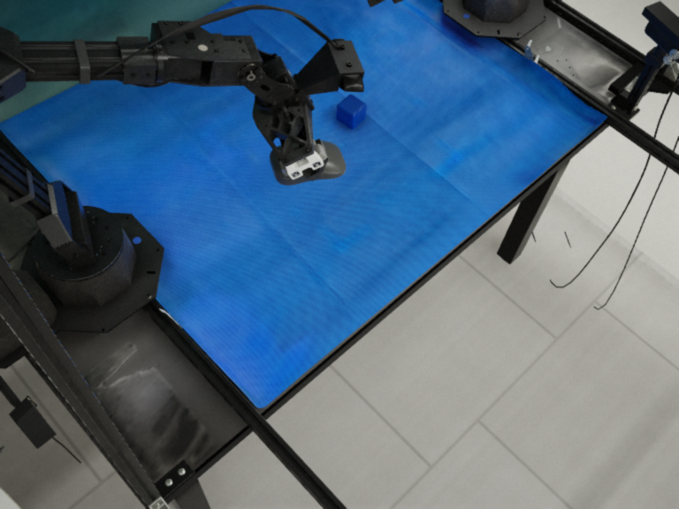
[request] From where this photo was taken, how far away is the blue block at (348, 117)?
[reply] About 1.28 m
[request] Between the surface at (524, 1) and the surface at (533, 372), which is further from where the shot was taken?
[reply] The surface at (533, 372)
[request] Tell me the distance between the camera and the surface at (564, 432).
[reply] About 1.80 m
